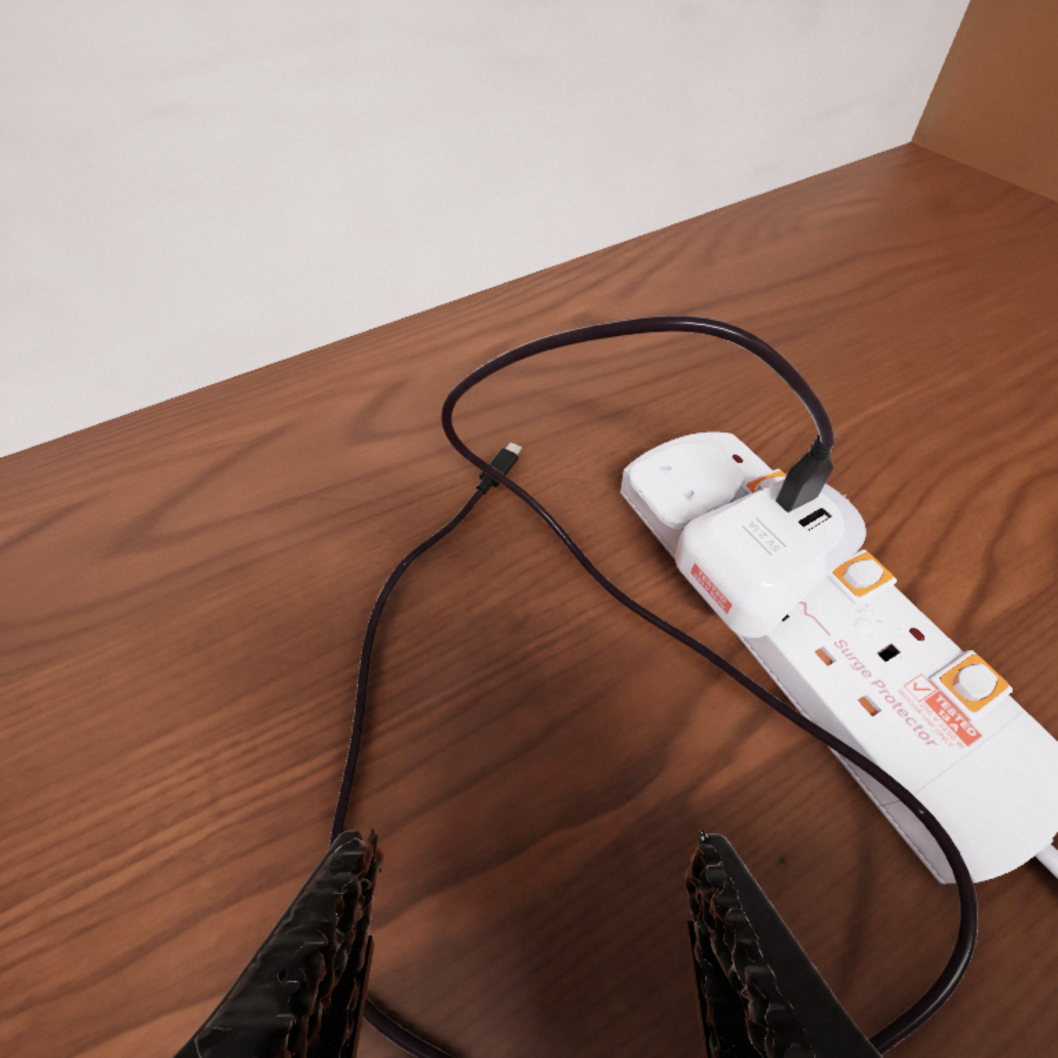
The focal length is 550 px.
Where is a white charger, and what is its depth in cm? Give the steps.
Position in the image: (745, 559)
Endpoints: (705, 599), (833, 488)
Span in the image = sqrt((833 - 705)**2 + (599 - 488)**2) = 169 px
Physical span ~ 6.9 cm
Depth = focal length * physical span / span in the image = 550 * 6.9 / 169 = 22.5 cm
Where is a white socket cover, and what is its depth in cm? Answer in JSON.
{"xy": [695, 478], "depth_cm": 26.3}
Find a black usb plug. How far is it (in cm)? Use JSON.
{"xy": [817, 469], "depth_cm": 19.6}
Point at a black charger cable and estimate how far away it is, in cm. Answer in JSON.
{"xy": [901, 1025], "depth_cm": 16.3}
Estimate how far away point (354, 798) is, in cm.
22.1
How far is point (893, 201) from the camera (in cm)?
44.3
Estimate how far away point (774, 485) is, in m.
0.22
